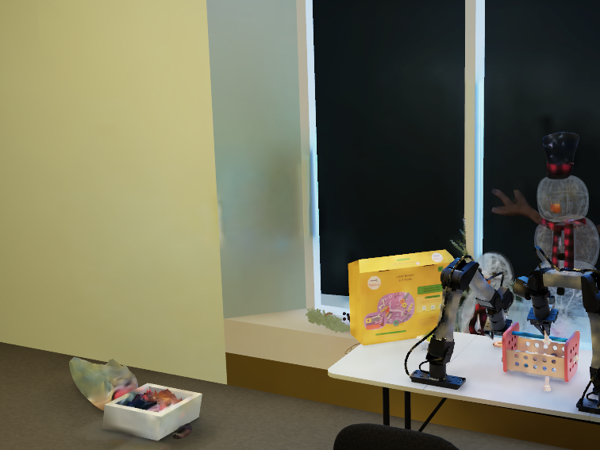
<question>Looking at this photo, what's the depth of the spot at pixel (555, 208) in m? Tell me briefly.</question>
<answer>Approximately 4.97 m.</answer>
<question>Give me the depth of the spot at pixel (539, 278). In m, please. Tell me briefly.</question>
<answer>3.89 m, roughly.</answer>
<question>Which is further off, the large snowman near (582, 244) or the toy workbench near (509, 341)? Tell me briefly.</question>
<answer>The large snowman.</answer>
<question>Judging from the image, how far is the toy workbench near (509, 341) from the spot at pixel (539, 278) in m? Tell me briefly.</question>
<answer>About 0.37 m, straight-line.</answer>
